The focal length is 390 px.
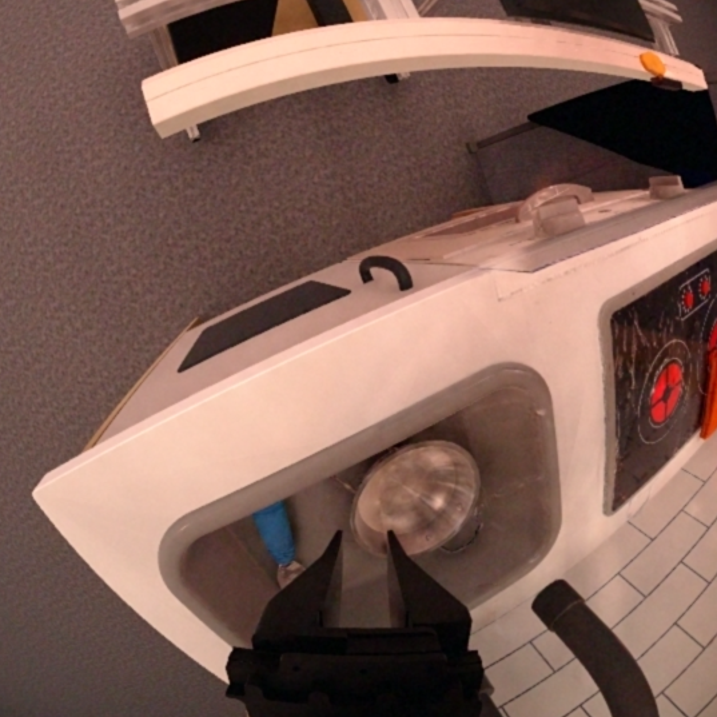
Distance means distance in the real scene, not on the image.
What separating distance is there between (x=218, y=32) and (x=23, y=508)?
113.4 cm

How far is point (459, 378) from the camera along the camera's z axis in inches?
7.35

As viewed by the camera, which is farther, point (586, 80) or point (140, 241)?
point (586, 80)

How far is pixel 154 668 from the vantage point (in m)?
0.91

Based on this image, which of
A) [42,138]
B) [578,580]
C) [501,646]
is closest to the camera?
[501,646]

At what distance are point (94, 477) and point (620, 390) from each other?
0.32m

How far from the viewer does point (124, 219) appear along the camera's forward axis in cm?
64.5

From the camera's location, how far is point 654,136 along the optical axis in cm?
37.7

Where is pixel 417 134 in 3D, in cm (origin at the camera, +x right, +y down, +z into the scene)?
(12.9, -51.0, 76.5)

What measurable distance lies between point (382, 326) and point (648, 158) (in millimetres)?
566

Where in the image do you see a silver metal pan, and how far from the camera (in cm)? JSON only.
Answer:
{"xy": [445, 474], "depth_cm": 27.1}

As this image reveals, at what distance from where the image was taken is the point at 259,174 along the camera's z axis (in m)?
0.70

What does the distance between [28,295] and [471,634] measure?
0.96 meters

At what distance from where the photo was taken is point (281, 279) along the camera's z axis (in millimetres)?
768

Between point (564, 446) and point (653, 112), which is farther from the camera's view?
point (653, 112)

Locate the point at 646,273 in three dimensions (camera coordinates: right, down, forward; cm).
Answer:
(20.1, -6.4, 21.3)

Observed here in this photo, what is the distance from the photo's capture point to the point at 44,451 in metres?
0.69

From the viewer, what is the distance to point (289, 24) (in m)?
0.55
